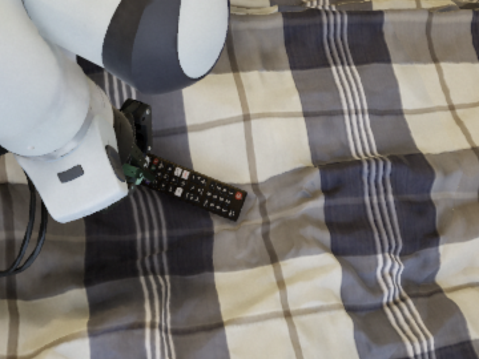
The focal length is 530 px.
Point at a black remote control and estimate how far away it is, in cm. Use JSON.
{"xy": [202, 198], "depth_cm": 67.4}
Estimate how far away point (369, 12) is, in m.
0.79
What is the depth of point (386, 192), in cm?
71.0
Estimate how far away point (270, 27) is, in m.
0.76
